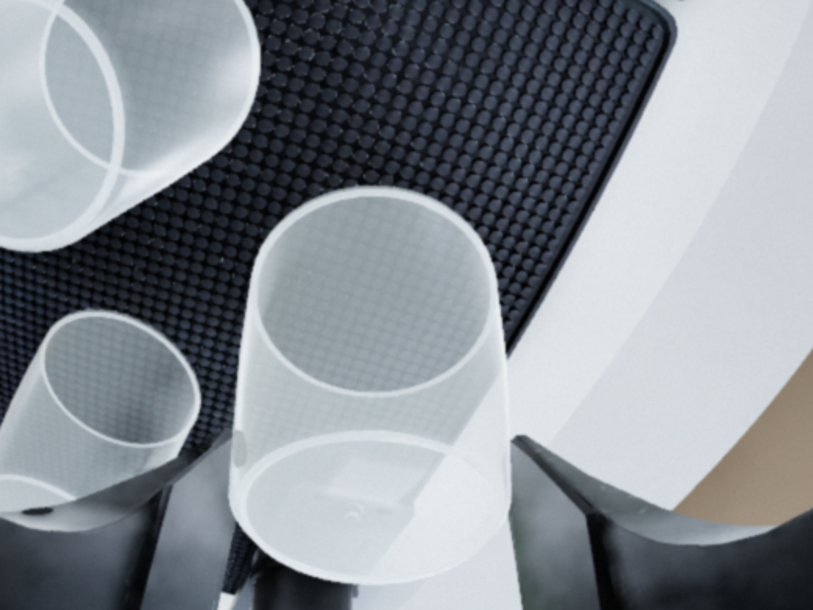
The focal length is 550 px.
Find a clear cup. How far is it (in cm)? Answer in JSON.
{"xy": [326, 345], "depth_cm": 12.2}
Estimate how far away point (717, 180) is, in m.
0.202
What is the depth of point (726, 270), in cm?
109.5
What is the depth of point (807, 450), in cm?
113.3
